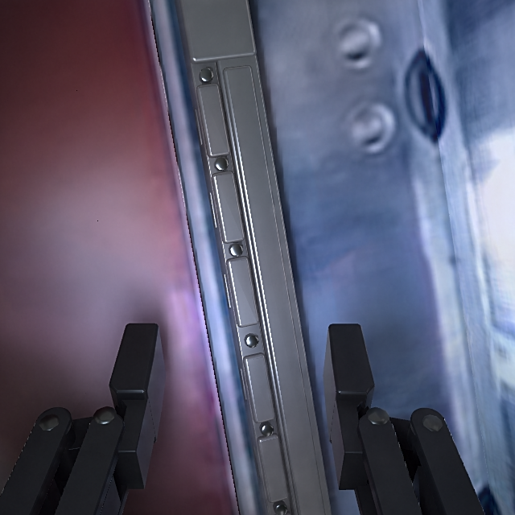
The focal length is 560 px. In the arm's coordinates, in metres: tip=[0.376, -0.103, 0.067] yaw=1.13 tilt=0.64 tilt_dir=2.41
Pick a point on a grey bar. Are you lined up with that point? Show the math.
Grey bar: pixel (209, 64)
Going straight down, the gripper lands at: (223, 332)
Error right in the image ≈ -0.005 m
Error up in the image ≈ 0.073 m
Image right, in the arm's axes = (cos(yaw), sin(yaw)) = (cos(1.13), sin(1.13)) = (0.427, 0.904)
Image up, in the arm's axes = (-sin(yaw), cos(yaw)) = (-0.904, 0.427)
Move = error right · image right + error up · image up = -0.005 · (0.427, 0.904) + 0.073 · (-0.904, 0.427) = (-0.068, 0.027) m
Target = tip + move = (0.376, -0.103) + (-0.068, 0.027) = (0.308, -0.076) m
Length of the move = √((-0.068)² + 0.027²) = 0.073 m
Lined up (within 0.02 m)? 0.073 ≥ 0.02, so no
